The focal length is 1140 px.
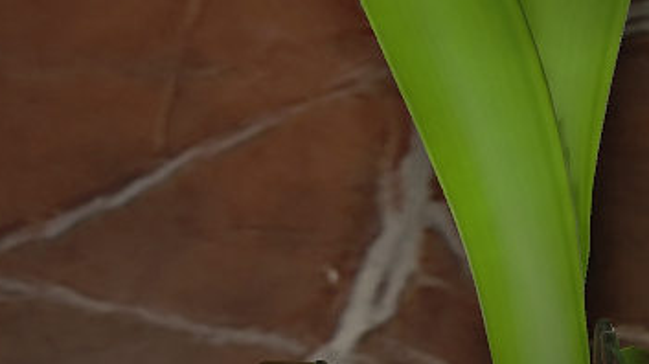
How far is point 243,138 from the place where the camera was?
0.150m

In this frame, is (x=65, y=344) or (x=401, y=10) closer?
(x=401, y=10)

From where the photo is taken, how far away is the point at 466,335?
151mm

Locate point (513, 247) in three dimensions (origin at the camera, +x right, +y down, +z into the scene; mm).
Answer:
(23, 8, 136)

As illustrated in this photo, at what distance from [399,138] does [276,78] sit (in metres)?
0.018

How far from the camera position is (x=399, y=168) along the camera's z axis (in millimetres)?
149

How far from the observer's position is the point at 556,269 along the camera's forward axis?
0.136 m

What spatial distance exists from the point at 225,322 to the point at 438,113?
0.138ft

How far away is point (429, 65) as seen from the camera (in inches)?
5.25

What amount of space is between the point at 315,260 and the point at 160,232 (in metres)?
0.021

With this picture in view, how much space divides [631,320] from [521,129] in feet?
0.115

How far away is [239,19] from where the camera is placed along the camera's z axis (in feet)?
0.487

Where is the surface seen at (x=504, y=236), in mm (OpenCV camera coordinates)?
(22, 6, 136)

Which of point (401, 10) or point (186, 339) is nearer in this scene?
point (401, 10)

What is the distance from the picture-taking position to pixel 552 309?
0.450 feet

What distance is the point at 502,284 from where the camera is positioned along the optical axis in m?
0.139

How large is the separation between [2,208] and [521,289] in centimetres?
6.9

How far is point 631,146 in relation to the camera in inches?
5.78

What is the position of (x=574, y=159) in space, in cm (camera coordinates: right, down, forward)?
(3.0, -0.3, 13.4)
